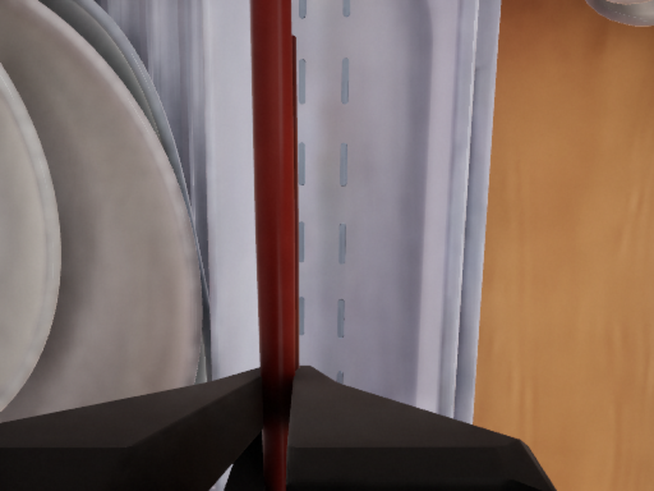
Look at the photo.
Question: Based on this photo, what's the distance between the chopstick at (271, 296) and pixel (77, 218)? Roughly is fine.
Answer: 0.09 m

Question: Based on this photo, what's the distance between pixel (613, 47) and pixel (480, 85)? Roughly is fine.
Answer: 0.09 m

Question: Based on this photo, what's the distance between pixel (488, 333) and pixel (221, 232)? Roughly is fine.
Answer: 0.12 m

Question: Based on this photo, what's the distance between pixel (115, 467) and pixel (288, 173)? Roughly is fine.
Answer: 0.05 m

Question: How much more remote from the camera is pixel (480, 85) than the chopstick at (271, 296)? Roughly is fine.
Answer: 0.03 m

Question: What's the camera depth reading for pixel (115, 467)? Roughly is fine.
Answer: 0.03 m

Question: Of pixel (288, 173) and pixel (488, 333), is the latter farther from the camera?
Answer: yes

